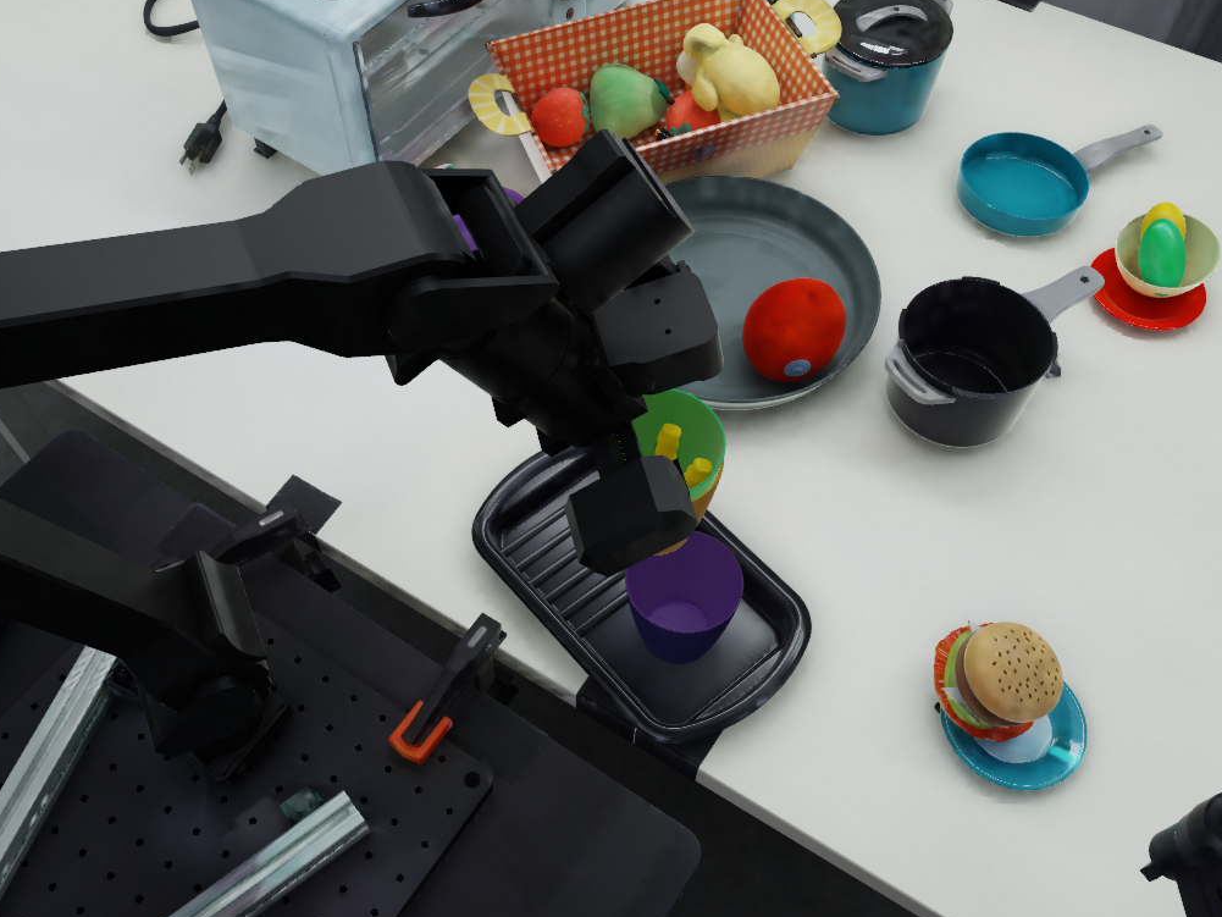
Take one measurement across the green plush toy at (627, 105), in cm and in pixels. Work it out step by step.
True span ≈ 6.9 cm
Opposite edges: (591, 89), (659, 119)
Span in pixels = √((659 - 591)² + (119 - 89)²) = 74 px
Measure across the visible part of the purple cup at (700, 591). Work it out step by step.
True span ≈ 8.0 cm
Opposite edges: (637, 627), (740, 570)
Span in pixels = √((740 - 637)² + (627 - 570)²) = 118 px
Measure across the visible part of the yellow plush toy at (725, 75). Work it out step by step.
True span ≈ 6.4 cm
Opposite edges: (698, 103), (751, 50)
Span in pixels = √((751 - 698)² + (103 - 50)²) = 75 px
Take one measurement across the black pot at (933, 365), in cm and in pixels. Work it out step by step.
True span ≈ 11.4 cm
Opposite edges: (917, 295), (1043, 375)
Span in pixels = √((1043 - 917)² + (375 - 295)²) = 149 px
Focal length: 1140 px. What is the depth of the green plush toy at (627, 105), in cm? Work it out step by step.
Distance = focal length × true span / span in pixels = 1140 × 6.9 / 74 = 106.3 cm
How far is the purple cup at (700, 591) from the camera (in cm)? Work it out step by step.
Distance = focal length × true span / span in pixels = 1140 × 8.0 / 118 = 77.3 cm
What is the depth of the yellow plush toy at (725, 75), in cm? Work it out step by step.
Distance = focal length × true span / span in pixels = 1140 × 6.4 / 75 = 97.3 cm
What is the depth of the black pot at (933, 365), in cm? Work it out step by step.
Distance = focal length × true span / span in pixels = 1140 × 11.4 / 149 = 87.2 cm
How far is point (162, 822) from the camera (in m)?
0.737
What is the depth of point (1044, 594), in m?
0.841
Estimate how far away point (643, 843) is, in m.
0.740
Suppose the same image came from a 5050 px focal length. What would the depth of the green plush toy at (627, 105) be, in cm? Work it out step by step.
Distance = focal length × true span / span in pixels = 5050 × 6.9 / 74 = 470.9 cm
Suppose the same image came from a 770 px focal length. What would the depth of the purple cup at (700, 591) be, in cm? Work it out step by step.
Distance = focal length × true span / span in pixels = 770 × 8.0 / 118 = 52.2 cm
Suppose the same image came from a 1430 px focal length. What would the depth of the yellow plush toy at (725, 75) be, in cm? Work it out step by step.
Distance = focal length × true span / span in pixels = 1430 × 6.4 / 75 = 122.0 cm
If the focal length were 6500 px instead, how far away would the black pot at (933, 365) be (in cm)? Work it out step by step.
Distance = focal length × true span / span in pixels = 6500 × 11.4 / 149 = 497.3 cm
